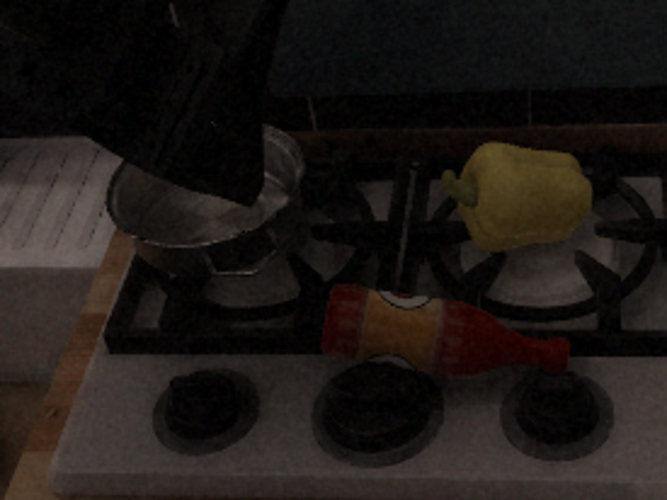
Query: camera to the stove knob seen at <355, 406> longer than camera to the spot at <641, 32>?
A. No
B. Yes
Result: A
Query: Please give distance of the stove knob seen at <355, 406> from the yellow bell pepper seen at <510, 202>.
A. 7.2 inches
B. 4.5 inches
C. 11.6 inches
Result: B
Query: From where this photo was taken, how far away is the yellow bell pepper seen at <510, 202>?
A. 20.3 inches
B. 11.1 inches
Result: A
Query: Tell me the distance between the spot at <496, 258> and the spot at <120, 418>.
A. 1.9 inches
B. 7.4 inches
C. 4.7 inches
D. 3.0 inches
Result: B
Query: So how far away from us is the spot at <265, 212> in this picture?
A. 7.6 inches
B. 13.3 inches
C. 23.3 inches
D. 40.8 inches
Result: C
